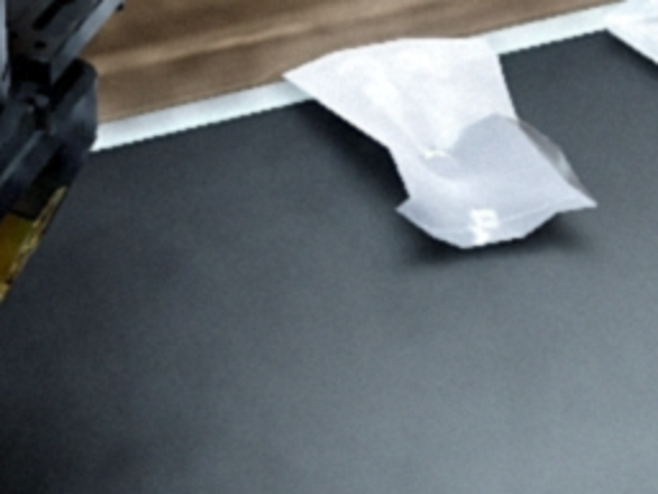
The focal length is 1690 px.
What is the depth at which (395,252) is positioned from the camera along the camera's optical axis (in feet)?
1.555

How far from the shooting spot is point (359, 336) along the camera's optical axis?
44.8cm

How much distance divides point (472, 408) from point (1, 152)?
0.572 feet

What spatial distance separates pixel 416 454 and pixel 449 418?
0.016 m

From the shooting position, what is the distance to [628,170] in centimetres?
51.1

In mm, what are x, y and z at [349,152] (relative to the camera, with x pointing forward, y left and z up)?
(505, -6, 28)

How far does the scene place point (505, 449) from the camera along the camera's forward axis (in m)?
0.423

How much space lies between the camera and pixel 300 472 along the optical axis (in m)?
0.411

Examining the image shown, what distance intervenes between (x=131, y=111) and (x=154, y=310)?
8.0 cm

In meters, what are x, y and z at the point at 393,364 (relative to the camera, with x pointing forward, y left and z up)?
(0.441, -0.017, -0.031)

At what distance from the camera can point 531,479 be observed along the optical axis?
0.416 metres

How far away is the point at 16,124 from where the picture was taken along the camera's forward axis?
30.2 cm

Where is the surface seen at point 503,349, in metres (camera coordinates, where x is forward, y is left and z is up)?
(0.449, -0.046, -0.027)

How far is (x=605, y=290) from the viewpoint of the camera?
0.470m

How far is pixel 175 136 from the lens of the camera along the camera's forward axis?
50.3cm
